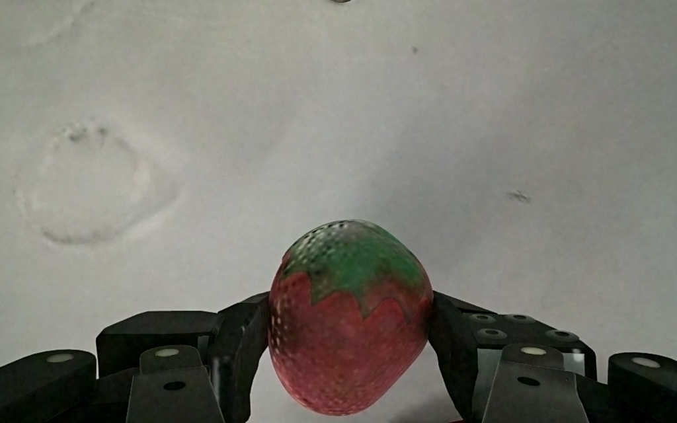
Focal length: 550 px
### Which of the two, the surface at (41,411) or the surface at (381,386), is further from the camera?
the surface at (381,386)

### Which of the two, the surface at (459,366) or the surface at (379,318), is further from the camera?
the surface at (379,318)

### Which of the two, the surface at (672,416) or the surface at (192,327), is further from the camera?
the surface at (192,327)

